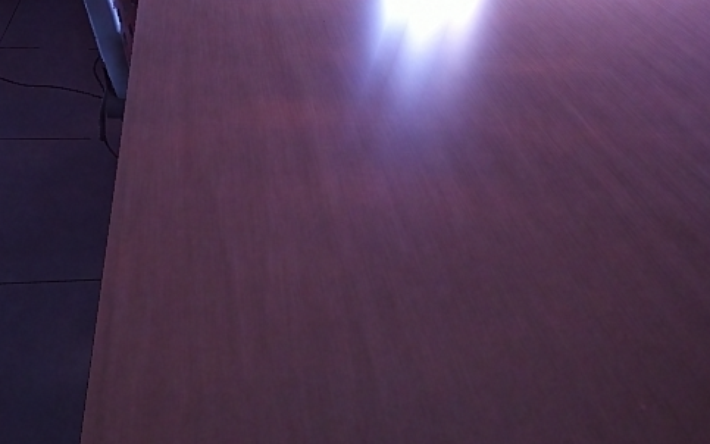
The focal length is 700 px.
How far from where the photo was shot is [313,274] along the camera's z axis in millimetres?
441

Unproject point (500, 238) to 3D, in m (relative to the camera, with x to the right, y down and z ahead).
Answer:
(0.102, 0.012, 0.492)

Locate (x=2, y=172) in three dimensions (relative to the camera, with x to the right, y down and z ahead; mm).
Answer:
(-899, -125, 1775)

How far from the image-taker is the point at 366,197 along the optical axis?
20.32 inches

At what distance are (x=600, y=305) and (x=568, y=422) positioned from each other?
4.13 inches

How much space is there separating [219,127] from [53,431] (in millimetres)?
849

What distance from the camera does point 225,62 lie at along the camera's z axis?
2.219 feet

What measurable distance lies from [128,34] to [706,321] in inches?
36.15

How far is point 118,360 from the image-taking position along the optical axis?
0.37 meters

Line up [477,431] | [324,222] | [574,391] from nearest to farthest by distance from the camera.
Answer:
[477,431]
[574,391]
[324,222]

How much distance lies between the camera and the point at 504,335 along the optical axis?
41.4 cm

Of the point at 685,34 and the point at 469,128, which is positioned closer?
the point at 469,128

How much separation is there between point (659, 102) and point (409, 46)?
255 mm

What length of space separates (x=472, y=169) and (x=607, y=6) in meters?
0.48

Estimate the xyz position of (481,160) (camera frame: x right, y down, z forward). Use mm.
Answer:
(103, -49, 576)

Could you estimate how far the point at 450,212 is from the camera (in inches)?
20.16

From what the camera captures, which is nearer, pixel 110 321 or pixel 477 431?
pixel 477 431

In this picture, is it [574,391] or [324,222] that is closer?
[574,391]

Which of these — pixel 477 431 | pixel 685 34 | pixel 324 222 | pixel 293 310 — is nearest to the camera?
pixel 477 431

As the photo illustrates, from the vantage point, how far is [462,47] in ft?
2.50

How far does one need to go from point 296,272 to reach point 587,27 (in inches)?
22.81

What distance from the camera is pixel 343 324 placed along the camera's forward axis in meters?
0.41

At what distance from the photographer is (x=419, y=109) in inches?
25.12
